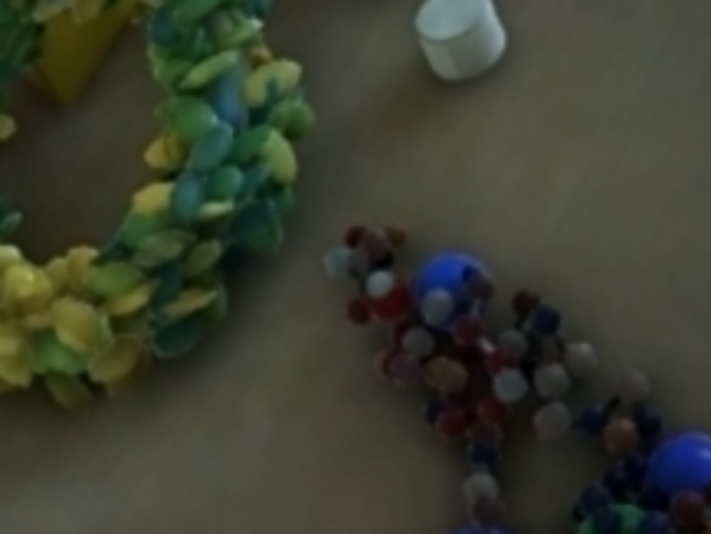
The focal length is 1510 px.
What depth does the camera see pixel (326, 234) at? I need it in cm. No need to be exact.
51 cm
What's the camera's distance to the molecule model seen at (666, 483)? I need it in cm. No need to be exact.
39 cm
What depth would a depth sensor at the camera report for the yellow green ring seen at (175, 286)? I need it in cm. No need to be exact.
47 cm
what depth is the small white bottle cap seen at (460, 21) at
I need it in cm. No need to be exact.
51 cm
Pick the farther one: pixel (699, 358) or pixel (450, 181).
pixel (450, 181)
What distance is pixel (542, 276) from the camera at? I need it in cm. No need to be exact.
46 cm
